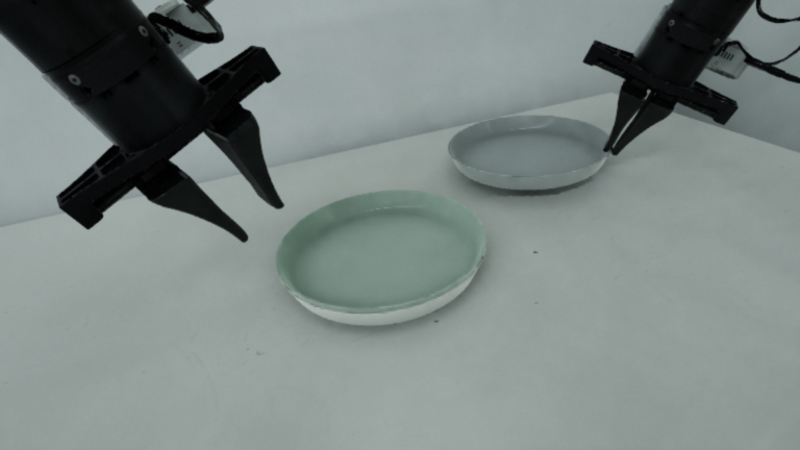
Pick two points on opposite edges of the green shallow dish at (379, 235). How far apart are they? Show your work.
Actual span ≈ 18.5 cm
Opposite edges: (276, 269), (486, 234)
Span in the image = sqrt((486 - 276)^2 + (269 - 234)^2) = 213 px
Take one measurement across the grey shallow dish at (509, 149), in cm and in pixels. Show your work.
Actual span ≈ 18.1 cm
Opposite edges: (449, 152), (610, 152)
Span in the image = 610 - 449 = 161 px
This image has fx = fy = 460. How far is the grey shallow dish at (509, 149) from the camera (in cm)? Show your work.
Distance = focal length * actual span / span in the image = 460 * 18.1 / 161 = 51.7 cm
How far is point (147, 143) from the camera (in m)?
0.25
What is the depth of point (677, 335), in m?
0.32
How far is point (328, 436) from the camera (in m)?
0.28
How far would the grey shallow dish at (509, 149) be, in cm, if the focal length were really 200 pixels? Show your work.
Distance = focal length * actual span / span in the image = 200 * 18.1 / 161 = 22.5 cm
